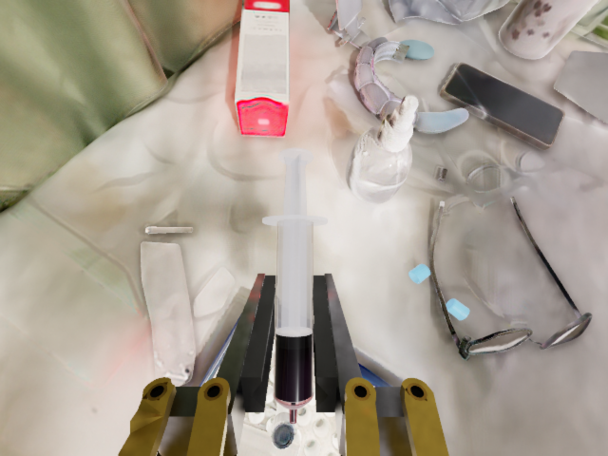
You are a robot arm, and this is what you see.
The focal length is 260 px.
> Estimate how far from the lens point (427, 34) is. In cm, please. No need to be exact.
42 centimeters
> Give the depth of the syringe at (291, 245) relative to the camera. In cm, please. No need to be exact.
14 centimeters
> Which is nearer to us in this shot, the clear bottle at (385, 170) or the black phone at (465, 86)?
the clear bottle
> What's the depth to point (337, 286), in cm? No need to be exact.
26 centimeters
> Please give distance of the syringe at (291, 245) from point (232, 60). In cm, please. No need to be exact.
34 centimeters
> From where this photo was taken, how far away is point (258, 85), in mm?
284 millimeters
